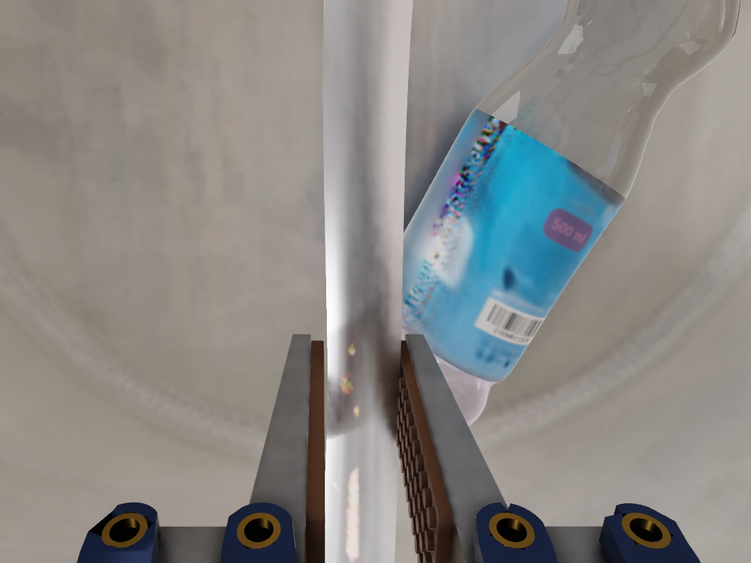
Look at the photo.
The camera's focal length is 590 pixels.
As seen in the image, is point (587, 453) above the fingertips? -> No.
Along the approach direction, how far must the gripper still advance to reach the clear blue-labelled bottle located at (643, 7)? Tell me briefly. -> 86 mm forward.
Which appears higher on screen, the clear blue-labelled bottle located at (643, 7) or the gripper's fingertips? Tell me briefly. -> The clear blue-labelled bottle located at (643, 7) is higher in the shot.
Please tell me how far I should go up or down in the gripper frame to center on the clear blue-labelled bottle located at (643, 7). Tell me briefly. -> Offset is 84 mm up.
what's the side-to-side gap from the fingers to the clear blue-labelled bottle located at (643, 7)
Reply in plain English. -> 96 mm to the right to line up with the clear blue-labelled bottle located at (643, 7).
